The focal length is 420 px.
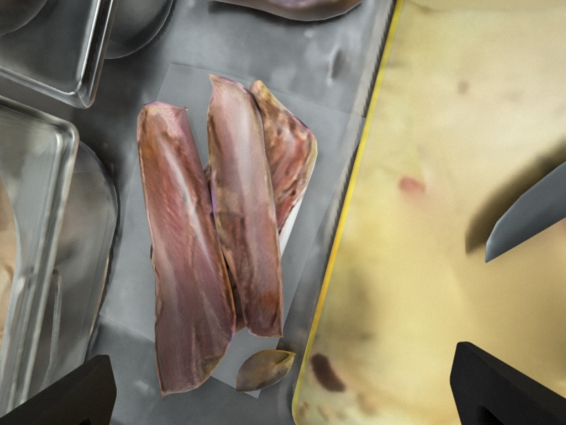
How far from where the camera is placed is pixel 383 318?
0.244 meters

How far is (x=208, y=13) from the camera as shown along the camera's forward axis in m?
0.261

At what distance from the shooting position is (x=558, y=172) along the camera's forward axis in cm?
18.6

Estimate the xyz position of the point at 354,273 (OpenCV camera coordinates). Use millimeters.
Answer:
(41, 35, 244)

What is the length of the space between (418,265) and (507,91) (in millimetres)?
100

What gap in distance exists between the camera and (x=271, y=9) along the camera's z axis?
9.05 inches

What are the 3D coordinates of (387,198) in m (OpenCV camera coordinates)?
(0.058, -0.007, 0.233)

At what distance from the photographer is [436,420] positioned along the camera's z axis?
244mm

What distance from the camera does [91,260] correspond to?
273 millimetres

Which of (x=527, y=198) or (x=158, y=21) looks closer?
(x=527, y=198)

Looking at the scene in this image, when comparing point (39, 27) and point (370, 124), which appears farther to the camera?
point (370, 124)

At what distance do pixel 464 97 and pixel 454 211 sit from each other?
59 millimetres

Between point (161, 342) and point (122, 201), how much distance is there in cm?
10.5

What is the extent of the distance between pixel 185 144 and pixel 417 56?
0.133 m

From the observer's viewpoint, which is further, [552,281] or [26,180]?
[552,281]

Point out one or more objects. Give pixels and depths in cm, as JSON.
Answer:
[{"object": "pink meat strip", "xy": [194, 316], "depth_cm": 24.6}, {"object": "long knife", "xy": [539, 210], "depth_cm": 19.3}]

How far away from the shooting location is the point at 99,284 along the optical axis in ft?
0.969

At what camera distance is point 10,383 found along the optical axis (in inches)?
8.46
